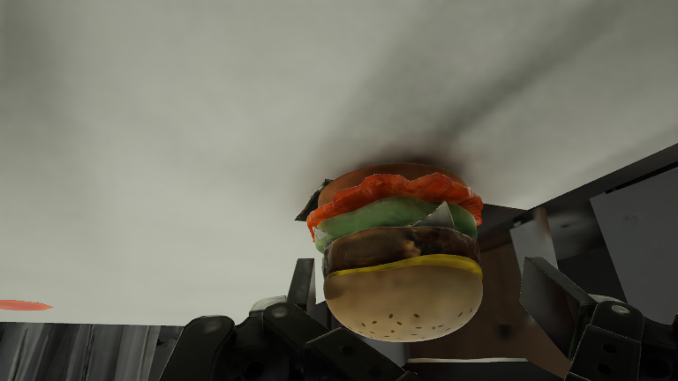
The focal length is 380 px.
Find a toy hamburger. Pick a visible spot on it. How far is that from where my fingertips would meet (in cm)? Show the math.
Where the fingertips would meet: pixel (412, 265), depth ≈ 17.0 cm
Toy hamburger: pixel (391, 294), depth ≈ 12.9 cm
Ahead = object depth − fingertip depth = 12.9 − 17.0 = -4.1 cm
Right of the fingertips ≈ -1.5 cm
Down from the fingertips ≈ 0.2 cm
Straight-line distance = √(ahead² + right² + down²) = √((-4.1)² + (-1.5)² + 0.2²) = 4.4 cm
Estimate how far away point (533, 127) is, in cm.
13.2
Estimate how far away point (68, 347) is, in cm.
138.2
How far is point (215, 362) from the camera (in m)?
0.093
